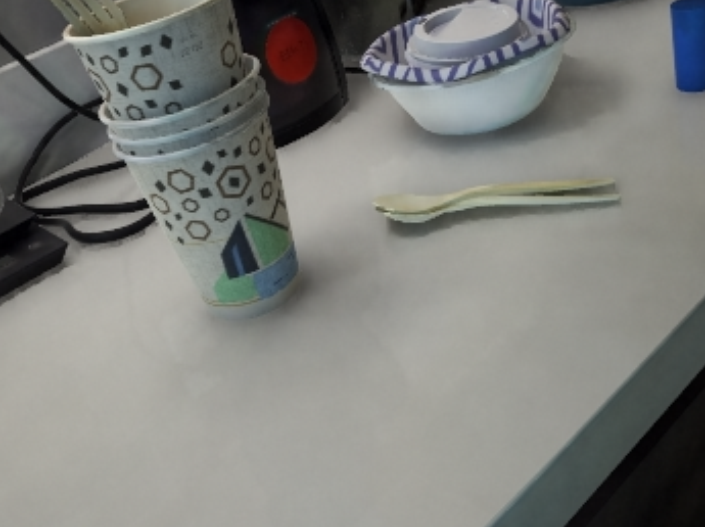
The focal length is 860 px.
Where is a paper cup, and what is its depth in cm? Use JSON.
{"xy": [129, 72], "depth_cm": 41.0}
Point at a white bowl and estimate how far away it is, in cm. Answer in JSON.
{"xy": [458, 117], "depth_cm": 60.9}
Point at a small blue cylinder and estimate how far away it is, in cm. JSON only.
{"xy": [703, 33], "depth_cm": 57.2}
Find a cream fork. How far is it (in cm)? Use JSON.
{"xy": [92, 3], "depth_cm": 43.0}
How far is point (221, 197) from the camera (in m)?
0.447
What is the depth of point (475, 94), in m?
0.588
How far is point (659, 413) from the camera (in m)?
0.401
